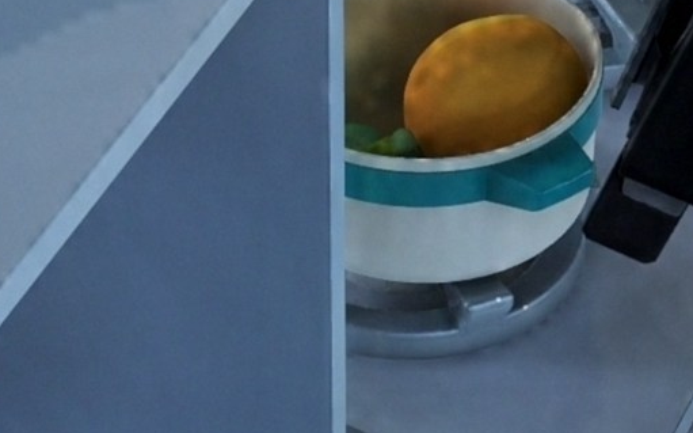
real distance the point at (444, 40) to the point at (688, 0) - 0.33 m
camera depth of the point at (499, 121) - 1.24 m
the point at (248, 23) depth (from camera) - 0.84 m
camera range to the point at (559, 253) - 1.28 m
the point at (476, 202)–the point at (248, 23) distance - 0.38 m
